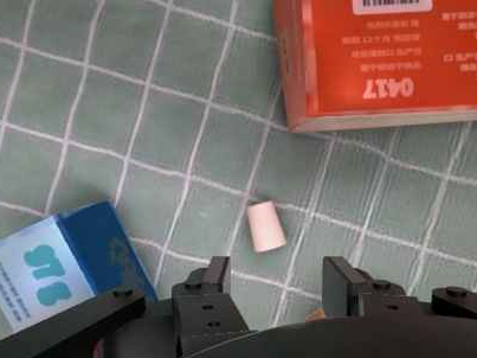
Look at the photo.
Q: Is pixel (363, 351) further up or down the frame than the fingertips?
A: down
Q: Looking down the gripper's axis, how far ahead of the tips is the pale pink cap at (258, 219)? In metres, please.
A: around 0.085 metres
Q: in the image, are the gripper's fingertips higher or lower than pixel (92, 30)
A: lower
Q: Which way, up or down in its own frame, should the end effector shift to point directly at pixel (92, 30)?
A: up
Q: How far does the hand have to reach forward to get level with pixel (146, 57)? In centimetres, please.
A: around 10.5 centimetres
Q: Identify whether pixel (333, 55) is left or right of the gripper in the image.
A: right
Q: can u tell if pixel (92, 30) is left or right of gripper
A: left
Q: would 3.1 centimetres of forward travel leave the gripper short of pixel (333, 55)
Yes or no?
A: yes
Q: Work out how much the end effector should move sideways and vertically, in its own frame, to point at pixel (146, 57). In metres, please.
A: left 0.073 metres, up 0.108 metres
